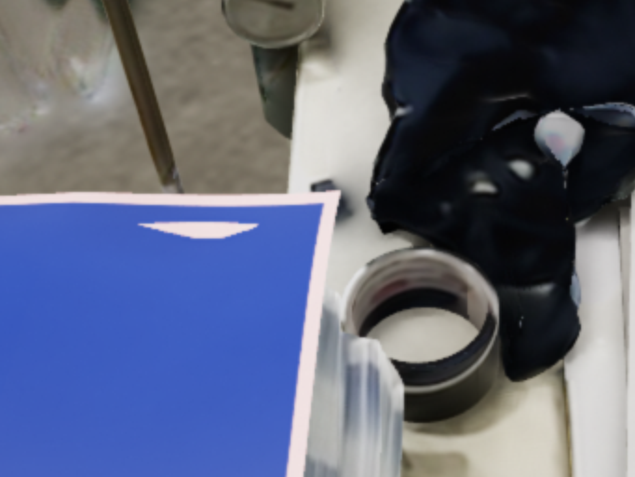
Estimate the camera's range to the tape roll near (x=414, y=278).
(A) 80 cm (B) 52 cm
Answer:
A
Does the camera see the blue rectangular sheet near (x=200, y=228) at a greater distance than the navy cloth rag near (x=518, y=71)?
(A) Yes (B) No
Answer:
B
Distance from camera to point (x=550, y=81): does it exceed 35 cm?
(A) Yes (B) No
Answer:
A
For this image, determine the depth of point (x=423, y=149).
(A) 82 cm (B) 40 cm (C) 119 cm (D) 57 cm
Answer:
A
